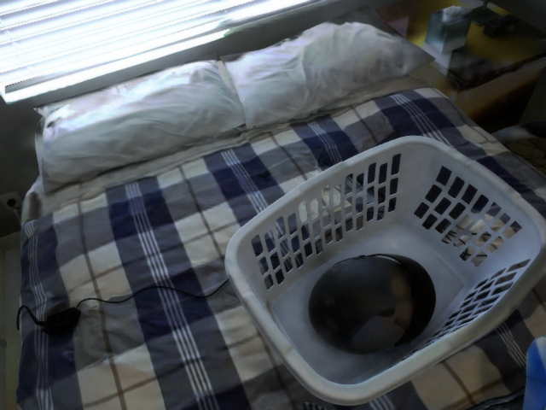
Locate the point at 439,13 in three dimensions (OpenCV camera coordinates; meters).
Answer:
(0.636, -0.730, 1.560)

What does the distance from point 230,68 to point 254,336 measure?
1063mm

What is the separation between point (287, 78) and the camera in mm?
1441

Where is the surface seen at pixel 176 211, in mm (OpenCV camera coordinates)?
(-276, 18, 1166)

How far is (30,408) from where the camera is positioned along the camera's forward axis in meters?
0.881

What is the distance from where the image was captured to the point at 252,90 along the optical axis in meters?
1.433

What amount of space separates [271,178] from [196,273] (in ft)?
1.203

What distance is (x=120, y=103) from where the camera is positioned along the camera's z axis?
1.405 m

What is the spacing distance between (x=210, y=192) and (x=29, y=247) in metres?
0.527

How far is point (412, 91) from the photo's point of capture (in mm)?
1456

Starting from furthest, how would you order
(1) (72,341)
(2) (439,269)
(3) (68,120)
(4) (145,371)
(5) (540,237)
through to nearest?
(3) (68,120) > (2) (439,269) > (1) (72,341) > (4) (145,371) > (5) (540,237)

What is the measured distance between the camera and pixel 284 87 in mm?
1417

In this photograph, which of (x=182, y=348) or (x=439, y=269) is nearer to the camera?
(x=182, y=348)

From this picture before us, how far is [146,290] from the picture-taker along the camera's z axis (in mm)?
1021

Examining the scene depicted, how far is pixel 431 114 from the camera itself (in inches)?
53.36

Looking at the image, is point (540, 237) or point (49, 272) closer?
point (540, 237)

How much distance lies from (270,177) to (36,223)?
27.53 inches
